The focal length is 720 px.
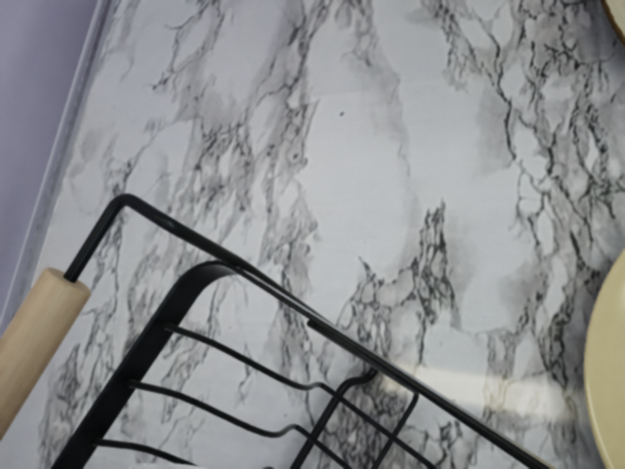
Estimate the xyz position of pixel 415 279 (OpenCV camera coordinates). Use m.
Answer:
(0.058, 0.026, 0.403)

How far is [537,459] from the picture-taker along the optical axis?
199mm

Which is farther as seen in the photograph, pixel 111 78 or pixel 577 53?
pixel 111 78

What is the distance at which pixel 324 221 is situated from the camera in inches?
17.47

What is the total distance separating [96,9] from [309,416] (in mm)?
434

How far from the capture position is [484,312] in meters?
0.38

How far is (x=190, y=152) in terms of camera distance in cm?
51.6

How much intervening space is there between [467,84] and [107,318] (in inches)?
11.39

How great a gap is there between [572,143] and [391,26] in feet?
0.49

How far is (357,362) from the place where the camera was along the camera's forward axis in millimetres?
403

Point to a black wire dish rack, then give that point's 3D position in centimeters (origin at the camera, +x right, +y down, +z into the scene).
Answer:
[21, 375], at (-10.0, 4.9, 24.6)

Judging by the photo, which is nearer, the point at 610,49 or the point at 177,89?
the point at 610,49

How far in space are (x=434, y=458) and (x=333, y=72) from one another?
0.25 metres

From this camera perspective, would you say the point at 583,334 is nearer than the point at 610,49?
Yes

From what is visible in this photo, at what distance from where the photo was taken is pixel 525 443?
348 mm

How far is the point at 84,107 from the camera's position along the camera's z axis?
608 mm

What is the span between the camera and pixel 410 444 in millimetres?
375

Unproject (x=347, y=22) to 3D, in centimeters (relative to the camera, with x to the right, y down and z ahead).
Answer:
(2.4, -14.4, 48.6)
